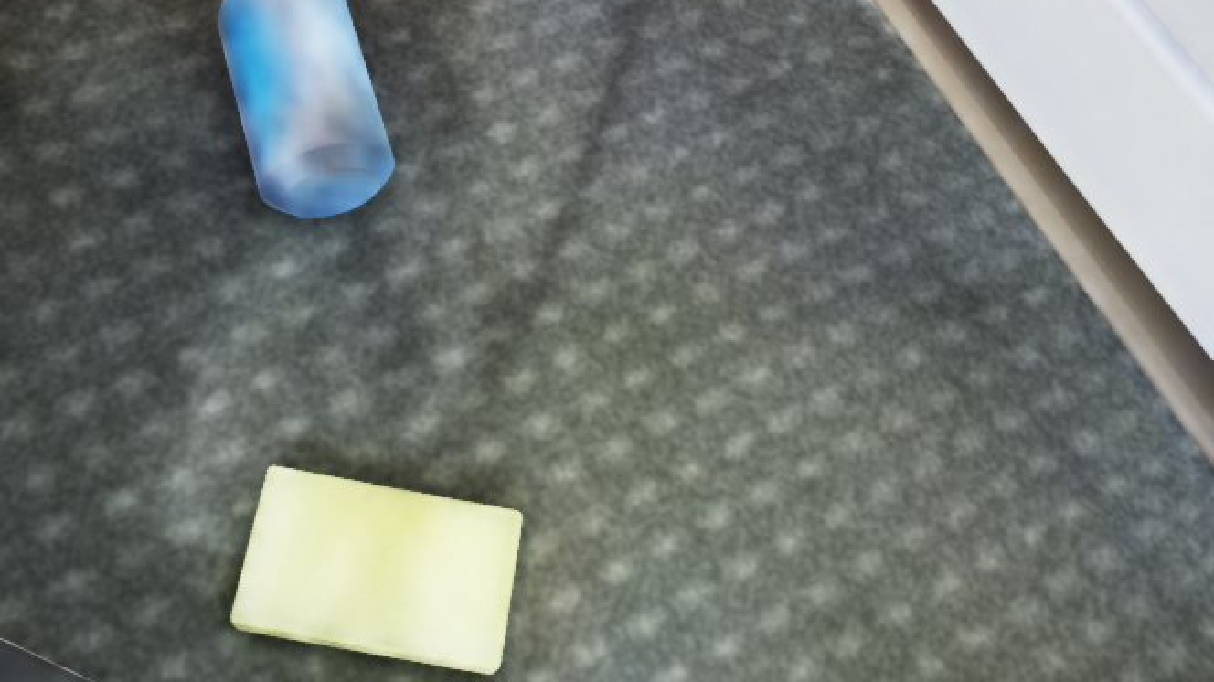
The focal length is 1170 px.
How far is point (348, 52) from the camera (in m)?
0.565
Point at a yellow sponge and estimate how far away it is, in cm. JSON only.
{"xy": [370, 551], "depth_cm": 50.0}
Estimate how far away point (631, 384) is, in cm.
57.1
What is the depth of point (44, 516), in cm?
51.1
